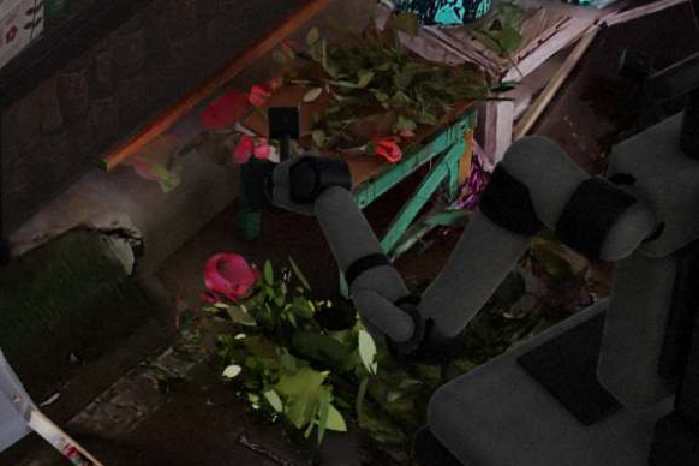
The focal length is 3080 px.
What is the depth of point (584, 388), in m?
4.15
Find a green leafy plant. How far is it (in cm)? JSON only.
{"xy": [308, 366], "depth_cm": 435.2}
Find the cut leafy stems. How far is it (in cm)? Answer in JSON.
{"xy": [432, 93], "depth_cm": 444.2}
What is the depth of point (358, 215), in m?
4.00
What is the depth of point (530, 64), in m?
4.58
